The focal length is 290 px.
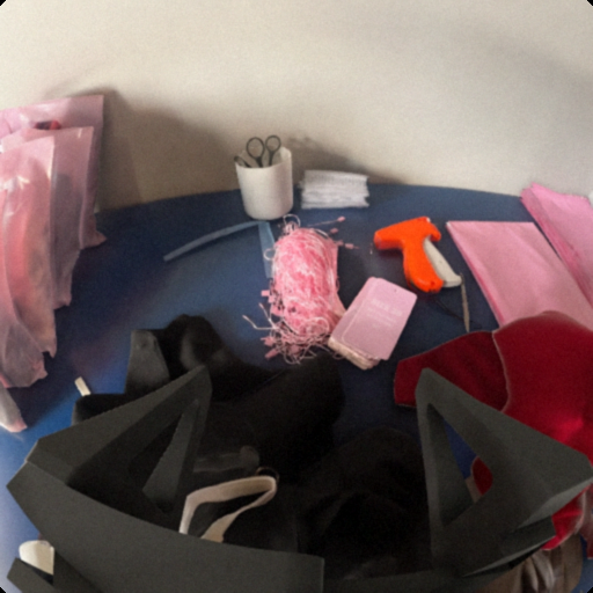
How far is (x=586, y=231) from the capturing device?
1.219ft

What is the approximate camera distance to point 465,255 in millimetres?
353

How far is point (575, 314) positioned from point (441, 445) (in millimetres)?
398

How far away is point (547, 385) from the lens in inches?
5.76

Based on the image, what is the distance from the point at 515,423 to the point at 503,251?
0.397 meters

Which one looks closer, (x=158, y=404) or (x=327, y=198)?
(x=158, y=404)

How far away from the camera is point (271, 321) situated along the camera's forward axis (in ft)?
0.996

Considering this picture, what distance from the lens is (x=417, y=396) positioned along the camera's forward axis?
10.8 centimetres

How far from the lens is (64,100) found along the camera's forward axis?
25.4cm

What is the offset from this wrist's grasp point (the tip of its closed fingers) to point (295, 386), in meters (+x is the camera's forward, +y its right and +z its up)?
(0.121, -0.007, -0.041)

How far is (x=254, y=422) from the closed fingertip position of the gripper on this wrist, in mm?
115

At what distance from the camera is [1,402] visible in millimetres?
199

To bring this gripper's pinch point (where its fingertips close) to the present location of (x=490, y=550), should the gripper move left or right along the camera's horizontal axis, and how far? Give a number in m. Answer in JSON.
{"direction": "right", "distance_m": 0.041}

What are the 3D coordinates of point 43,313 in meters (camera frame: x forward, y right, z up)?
(0.267, -0.326, -0.022)

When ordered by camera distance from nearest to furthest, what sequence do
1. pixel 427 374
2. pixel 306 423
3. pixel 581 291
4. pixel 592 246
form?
pixel 427 374
pixel 306 423
pixel 581 291
pixel 592 246

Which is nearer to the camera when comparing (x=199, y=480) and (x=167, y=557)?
(x=167, y=557)

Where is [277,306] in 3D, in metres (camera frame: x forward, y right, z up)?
(0.317, -0.021, -0.011)

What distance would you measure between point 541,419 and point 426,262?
22.9 centimetres

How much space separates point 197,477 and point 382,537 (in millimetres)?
131

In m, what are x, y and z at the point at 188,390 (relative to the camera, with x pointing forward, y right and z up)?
(0.094, -0.039, -0.034)

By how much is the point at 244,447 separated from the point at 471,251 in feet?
1.213

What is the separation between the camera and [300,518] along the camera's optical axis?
137 millimetres

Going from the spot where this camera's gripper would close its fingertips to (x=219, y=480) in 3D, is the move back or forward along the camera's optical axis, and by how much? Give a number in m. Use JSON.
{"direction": "forward", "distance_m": 0.034}

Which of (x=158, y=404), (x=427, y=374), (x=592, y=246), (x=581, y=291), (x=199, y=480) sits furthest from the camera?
(x=592, y=246)

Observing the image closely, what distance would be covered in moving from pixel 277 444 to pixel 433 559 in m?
0.141

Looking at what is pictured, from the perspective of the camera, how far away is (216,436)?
0.185 metres

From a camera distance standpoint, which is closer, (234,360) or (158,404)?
(158,404)
